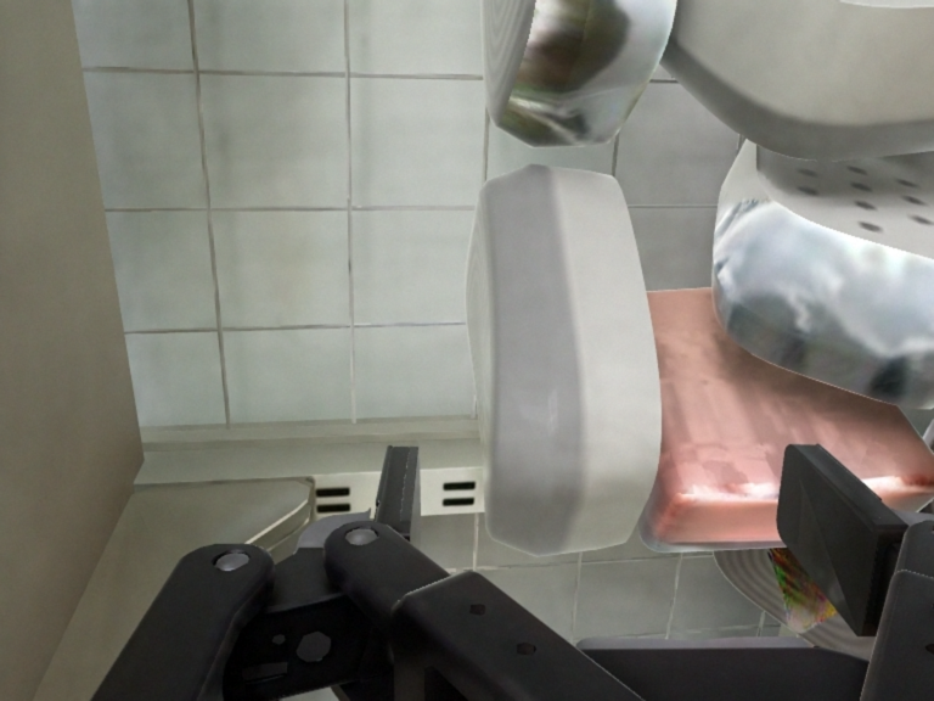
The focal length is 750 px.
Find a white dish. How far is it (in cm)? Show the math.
Position in the image: (573, 270)
Edges: (544, 165), (582, 551)
Apparent size = sqrt((582 - 544)**2 + (551 - 165)**2) = 388 px
Physical size ~ 12.8 cm
Depth = focal length * physical size / apparent size = 750 * 12.8 / 388 = 24.7 cm
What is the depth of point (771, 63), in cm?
20.0
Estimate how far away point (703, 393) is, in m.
0.25
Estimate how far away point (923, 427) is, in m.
0.28
